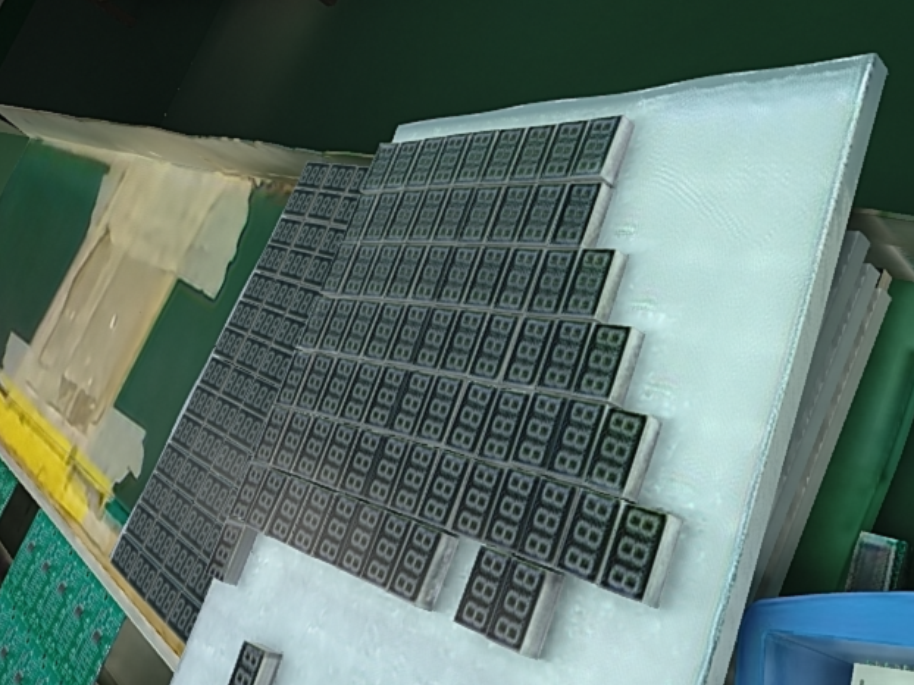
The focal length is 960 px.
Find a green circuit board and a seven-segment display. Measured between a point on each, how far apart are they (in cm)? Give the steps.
Green circuit board: pixel (33, 662), depth ≈ 62.9 cm
Seven-segment display: pixel (288, 504), depth ≈ 35.3 cm
Gap across the image ≈ 27.6 cm
Depth gap = 62.9 − 35.3 = 27.6 cm
Straight-line distance = √(gap across the image² + depth gap²) = √(27.6² + 27.6²) = 39.0 cm
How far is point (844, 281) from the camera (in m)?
0.27
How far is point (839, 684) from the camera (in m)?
0.26
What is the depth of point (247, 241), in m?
0.64
